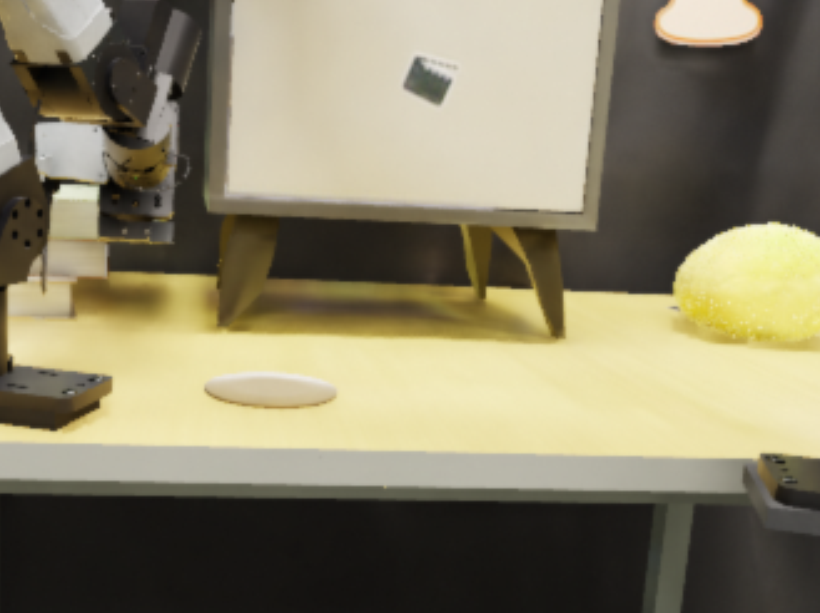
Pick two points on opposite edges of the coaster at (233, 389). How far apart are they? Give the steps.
True span: about 10.1 cm
Opposite edges: (205, 389), (335, 389)
Span in the image = 335 - 205 = 130 px
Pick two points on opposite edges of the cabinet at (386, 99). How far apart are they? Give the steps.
True span: about 39.7 cm
Opposite edges: (207, 94), (607, 106)
Span in the image = sqrt((607 - 207)^2 + (106 - 94)^2) = 400 px
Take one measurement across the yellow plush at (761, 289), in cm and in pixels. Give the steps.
True span: about 12.9 cm
Opposite edges: (761, 224), (761, 340)
Span in the image = 340 - 224 = 116 px
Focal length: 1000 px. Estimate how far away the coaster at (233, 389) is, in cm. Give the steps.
Depth = focal length * true span / span in the image = 1000 * 10.1 / 130 = 77.7 cm
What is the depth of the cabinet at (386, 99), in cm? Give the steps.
Depth = focal length * true span / span in the image = 1000 * 39.7 / 400 = 99.2 cm
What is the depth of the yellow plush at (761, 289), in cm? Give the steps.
Depth = focal length * true span / span in the image = 1000 * 12.9 / 116 = 111.2 cm
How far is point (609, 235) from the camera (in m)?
1.546
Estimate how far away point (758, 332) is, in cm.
109.3
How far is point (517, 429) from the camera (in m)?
0.704
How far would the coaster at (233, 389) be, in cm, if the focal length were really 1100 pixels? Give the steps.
Depth = focal length * true span / span in the image = 1100 * 10.1 / 130 = 85.5 cm
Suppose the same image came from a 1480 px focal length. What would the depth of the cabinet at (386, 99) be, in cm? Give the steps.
Depth = focal length * true span / span in the image = 1480 * 39.7 / 400 = 146.9 cm
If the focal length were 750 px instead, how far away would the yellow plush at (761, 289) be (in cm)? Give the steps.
Depth = focal length * true span / span in the image = 750 * 12.9 / 116 = 83.4 cm
